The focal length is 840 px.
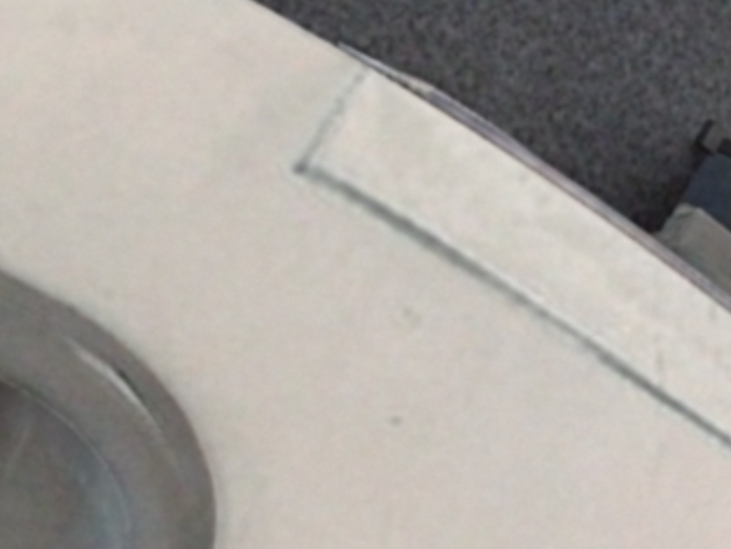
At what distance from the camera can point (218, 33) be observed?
0.322 feet

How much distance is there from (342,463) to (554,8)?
2.319ft

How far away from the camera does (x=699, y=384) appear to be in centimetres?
12.8

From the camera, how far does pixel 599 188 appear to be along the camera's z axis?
2.677 feet

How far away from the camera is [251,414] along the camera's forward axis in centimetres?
11.6

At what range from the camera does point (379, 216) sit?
0.110 m

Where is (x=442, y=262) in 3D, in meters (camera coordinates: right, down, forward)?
(0.010, -0.002, 0.113)

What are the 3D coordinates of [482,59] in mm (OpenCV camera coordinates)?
(110, -195, 753)

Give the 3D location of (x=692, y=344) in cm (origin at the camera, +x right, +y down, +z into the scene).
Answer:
(5.1, 1.0, 12.5)

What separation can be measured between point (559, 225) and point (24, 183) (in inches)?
2.80

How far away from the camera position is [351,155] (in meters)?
0.106

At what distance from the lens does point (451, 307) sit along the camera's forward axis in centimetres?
11.6

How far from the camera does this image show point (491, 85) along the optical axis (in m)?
0.763

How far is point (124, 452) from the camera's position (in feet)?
0.355
